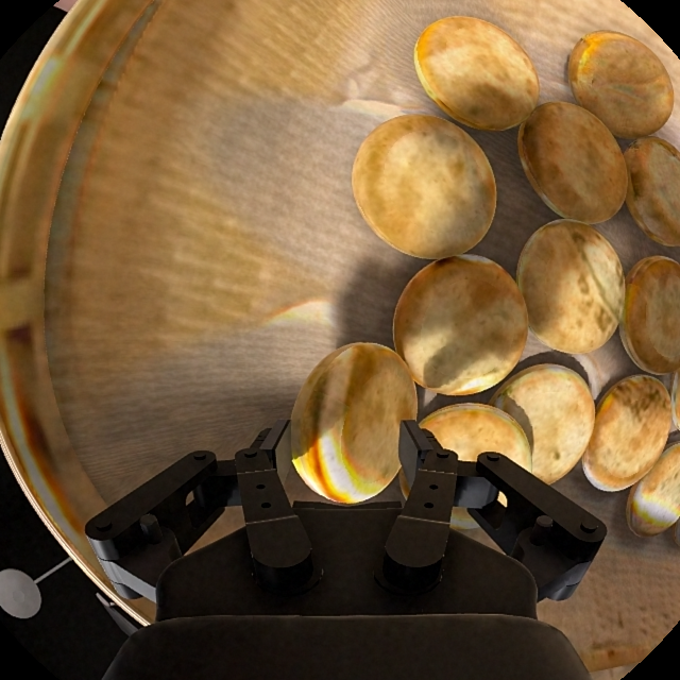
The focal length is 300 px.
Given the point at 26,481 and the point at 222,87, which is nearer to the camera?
the point at 26,481

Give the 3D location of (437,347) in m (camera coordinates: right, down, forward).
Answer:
(0.059, 0.005, 0.178)

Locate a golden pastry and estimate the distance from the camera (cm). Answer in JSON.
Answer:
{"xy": [327, 406], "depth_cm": 13.7}

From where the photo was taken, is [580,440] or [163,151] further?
[580,440]

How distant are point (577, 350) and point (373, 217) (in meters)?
0.165

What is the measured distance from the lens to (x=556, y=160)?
0.143 meters

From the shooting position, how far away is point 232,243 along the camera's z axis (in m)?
0.149

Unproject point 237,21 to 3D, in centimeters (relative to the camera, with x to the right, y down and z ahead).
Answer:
(-5.3, -16.3, 8.7)

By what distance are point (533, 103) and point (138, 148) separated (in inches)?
9.55

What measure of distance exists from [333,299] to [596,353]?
0.210 meters

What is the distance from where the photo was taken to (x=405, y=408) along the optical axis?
7.13 inches

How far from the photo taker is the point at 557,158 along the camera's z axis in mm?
143

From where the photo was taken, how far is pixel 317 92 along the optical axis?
0.466 feet

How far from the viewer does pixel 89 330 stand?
9.9 cm

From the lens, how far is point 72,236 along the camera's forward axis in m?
0.084

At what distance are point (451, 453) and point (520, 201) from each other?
185 millimetres

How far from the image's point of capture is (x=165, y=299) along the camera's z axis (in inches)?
5.06

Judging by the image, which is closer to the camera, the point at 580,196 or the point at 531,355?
the point at 580,196
